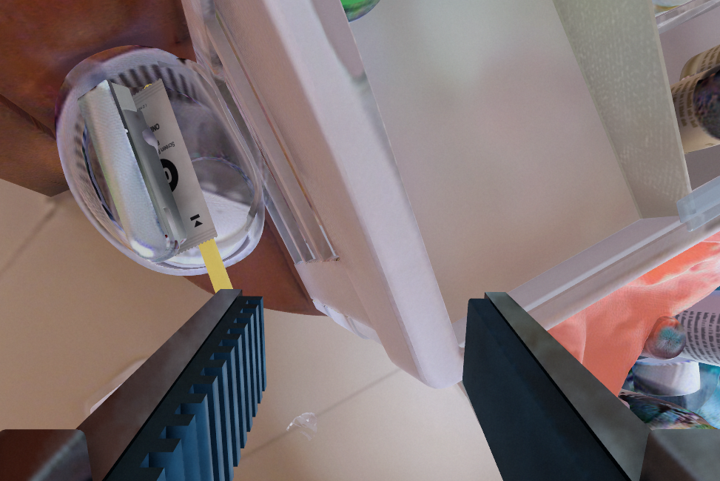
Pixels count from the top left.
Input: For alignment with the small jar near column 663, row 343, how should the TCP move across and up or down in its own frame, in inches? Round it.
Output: The alignment correction needed for the small jar near column 663, row 343 in the gripper frame is 7 inches to the right and 3 inches down.
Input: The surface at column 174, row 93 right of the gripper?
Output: no
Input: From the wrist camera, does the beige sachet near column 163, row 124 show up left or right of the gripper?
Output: Left, no doubt.
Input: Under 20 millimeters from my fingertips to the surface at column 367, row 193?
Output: no
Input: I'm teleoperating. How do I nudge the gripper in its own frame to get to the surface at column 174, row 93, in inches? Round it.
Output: Measured from the fingertips in the end effector's frame, the surface at column 174, row 93 lies 5 inches to the left, 2 inches up and 11 inches forward.
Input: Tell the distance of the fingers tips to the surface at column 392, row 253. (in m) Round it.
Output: The fingertips are 0.04 meters from the surface at column 392, row 253.
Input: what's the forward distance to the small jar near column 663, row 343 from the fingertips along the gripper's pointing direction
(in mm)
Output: Around 194 millimeters forward.
